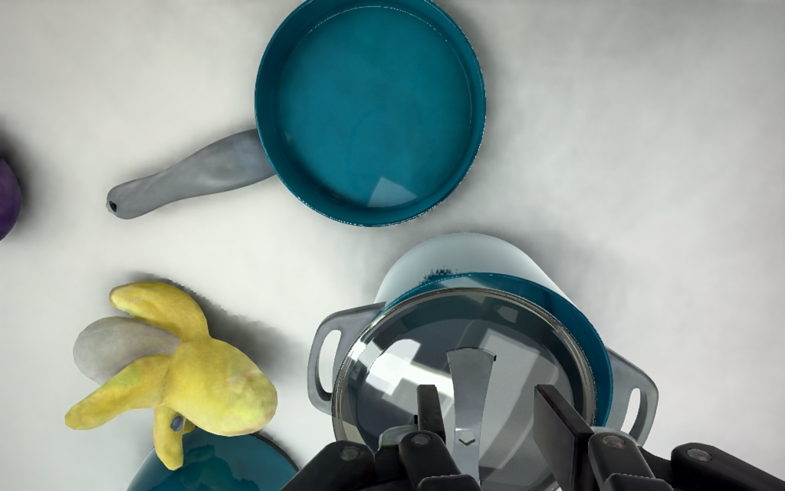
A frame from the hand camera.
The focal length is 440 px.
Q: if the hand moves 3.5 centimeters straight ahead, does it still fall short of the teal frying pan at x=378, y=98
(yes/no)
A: Yes
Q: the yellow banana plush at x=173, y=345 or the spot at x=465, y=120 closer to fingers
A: The spot at x=465, y=120
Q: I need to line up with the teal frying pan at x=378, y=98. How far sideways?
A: Left by 4.3 centimeters
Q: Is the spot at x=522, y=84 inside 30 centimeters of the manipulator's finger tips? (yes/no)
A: Yes
